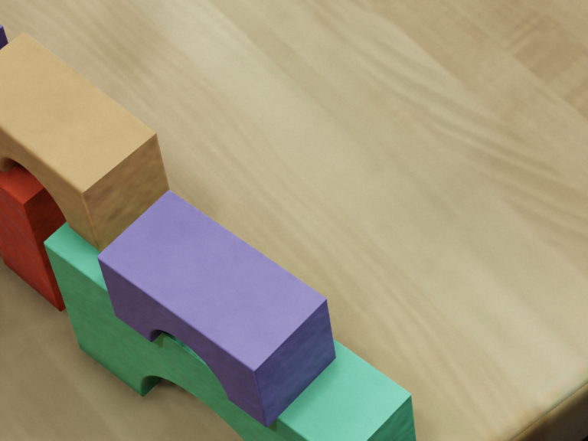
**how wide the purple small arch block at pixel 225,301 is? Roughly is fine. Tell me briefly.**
About 4 centimetres.

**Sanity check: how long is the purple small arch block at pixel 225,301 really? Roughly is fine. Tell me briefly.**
8 centimetres or so.

